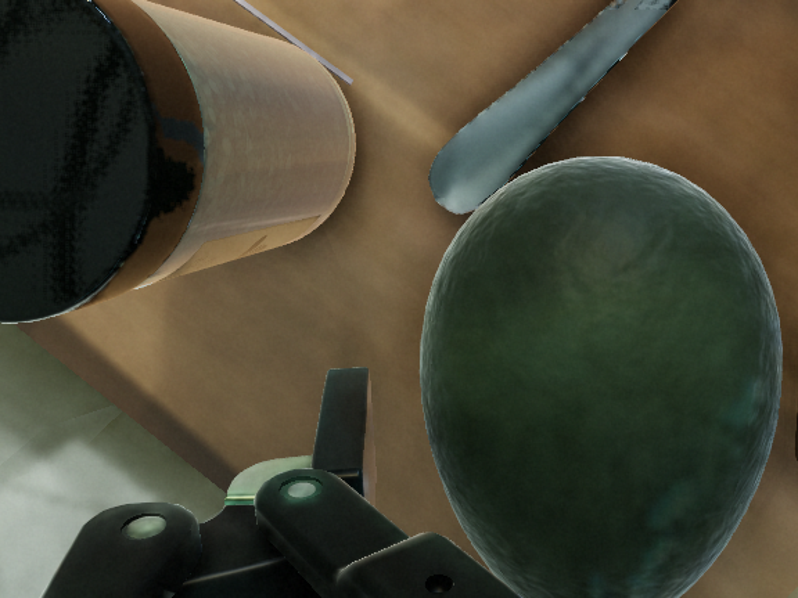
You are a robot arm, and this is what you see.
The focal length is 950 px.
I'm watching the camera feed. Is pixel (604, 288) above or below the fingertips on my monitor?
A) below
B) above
B
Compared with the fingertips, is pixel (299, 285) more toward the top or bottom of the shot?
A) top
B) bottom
A
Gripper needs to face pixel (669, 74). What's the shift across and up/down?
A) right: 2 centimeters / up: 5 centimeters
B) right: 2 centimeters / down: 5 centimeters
A
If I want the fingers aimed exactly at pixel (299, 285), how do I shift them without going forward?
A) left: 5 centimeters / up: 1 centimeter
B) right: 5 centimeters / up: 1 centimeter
A
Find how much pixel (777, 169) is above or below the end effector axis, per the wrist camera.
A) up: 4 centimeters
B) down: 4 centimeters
A
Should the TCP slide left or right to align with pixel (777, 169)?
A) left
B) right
B
